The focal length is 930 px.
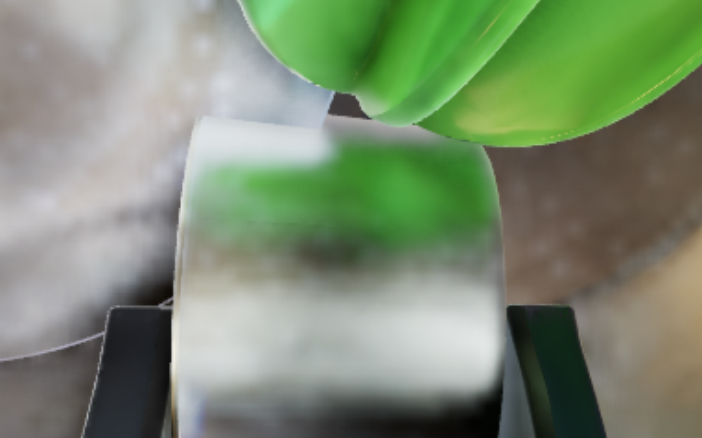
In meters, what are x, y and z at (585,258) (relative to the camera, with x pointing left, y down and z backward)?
(-0.033, 0.006, -0.132)

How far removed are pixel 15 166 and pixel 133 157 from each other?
0.012 metres

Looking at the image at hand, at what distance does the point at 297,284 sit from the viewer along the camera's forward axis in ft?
0.275

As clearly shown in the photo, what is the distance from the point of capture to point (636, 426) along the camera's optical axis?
12.9cm

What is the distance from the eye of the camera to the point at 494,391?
86mm

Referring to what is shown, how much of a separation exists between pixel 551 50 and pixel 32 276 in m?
0.057

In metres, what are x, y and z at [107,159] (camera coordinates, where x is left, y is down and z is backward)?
(0.025, -0.006, -0.096)

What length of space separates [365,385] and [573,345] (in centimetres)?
2.0

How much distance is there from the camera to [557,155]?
12.6 centimetres

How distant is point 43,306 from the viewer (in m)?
0.097

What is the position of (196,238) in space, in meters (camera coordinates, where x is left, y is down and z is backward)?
(0.014, 0.002, -0.084)

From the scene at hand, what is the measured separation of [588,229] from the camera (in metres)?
0.130

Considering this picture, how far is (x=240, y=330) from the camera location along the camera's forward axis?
8.2 centimetres

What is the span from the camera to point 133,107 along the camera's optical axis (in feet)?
0.311

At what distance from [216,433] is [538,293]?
2.59 inches

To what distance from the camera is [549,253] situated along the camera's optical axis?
0.132 meters
